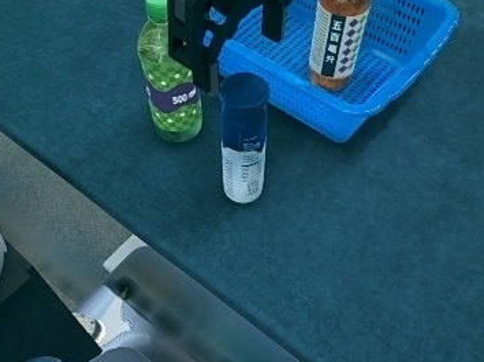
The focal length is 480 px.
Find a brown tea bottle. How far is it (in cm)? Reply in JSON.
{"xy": [335, 19], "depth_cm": 59.3}
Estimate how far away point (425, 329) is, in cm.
50.5
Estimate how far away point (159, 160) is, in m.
0.627
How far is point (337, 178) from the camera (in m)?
0.615
